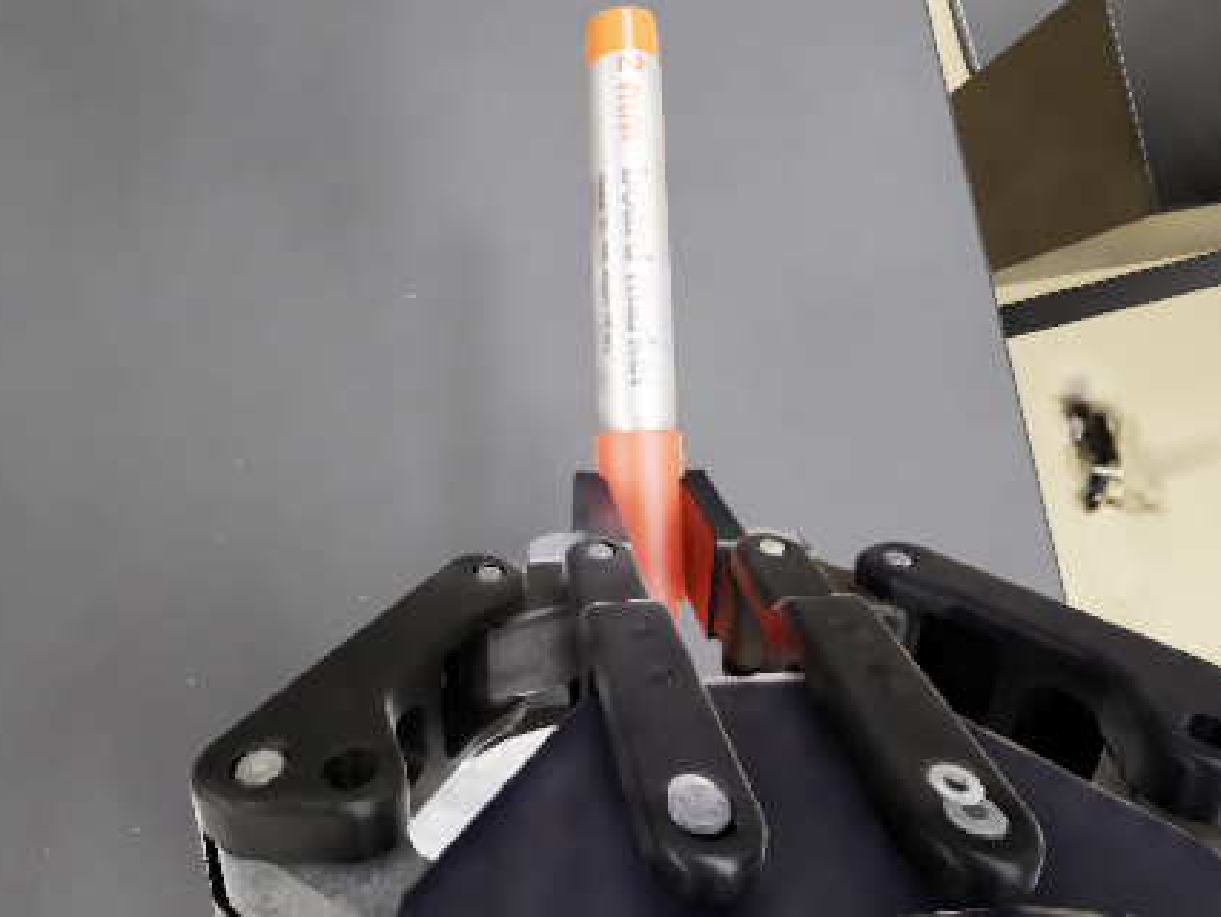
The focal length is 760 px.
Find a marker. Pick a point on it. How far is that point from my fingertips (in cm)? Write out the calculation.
Where the fingertips would meet: pixel (636, 509), depth ≈ 17.4 cm
Marker: pixel (637, 305), depth ≈ 16.3 cm
Forward = object depth − fingertip depth = 16.3 − 17.4 = -1.1 cm
Right of the fingertips ≈ -0.1 cm
Down from the fingertips ≈ -4.4 cm
Straight-line distance = √(forward² + right² + down²) = √((-1.1)² + (-0.1)² + (-4.4)²) = 4.5 cm
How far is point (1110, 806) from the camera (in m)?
0.079
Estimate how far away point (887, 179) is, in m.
0.281
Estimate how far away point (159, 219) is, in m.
0.270
